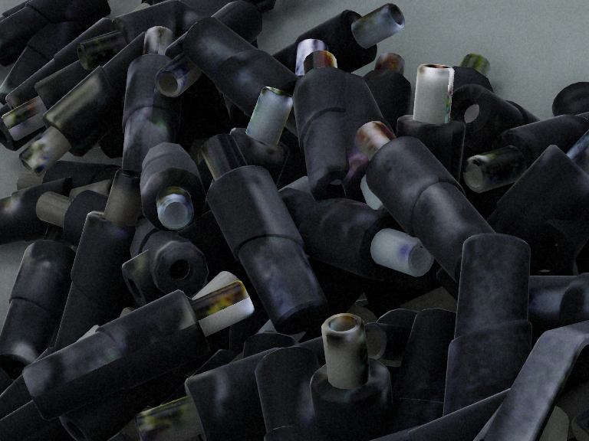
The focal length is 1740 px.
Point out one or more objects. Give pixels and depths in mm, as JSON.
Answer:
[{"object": "plug stem", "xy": [439, 197], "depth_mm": 410}]

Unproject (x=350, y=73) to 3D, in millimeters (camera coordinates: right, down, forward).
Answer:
(15, -39, 469)

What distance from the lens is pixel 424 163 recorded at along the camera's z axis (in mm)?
419

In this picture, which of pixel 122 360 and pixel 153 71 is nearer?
pixel 122 360

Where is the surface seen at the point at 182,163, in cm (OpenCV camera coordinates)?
(-3.0, -1.5, 46.8)

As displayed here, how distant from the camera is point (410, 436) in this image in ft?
1.118

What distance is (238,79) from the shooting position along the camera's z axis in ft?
1.636

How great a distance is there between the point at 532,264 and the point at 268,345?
0.218 ft

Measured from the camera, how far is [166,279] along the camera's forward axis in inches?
17.58

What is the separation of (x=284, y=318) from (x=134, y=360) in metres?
0.039

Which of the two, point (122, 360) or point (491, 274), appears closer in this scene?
point (491, 274)

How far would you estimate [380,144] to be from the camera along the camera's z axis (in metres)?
0.433

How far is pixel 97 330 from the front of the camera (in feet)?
1.384

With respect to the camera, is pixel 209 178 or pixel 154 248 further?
pixel 209 178

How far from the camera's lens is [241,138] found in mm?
474

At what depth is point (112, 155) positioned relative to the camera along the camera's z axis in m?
0.567

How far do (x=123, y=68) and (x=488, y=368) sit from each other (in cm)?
21.0
